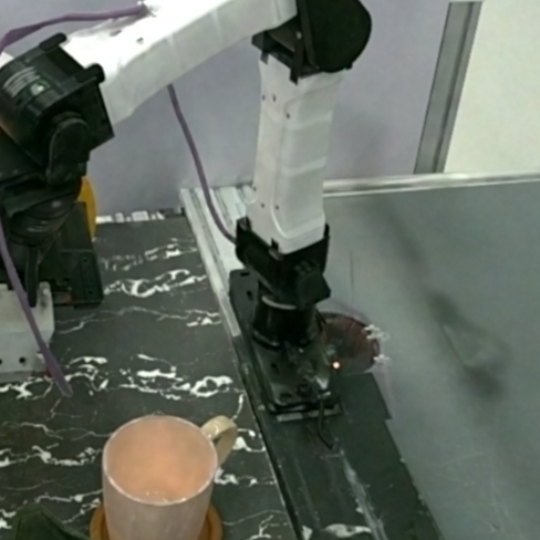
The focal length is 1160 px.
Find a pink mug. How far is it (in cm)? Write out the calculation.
Position in the image: (169, 463)
Edge pixels: (103, 460), (209, 502)
Size in the image = sqrt((209 - 103)^2 + (502 - 460)^2) = 114 px
Physical size: about 9.1 cm
Distance = focal length * physical size / size in the image = 1160 * 9.1 / 114 = 92.6 cm
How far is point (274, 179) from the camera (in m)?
1.04
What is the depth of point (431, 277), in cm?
132.0
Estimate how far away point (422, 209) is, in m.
1.43
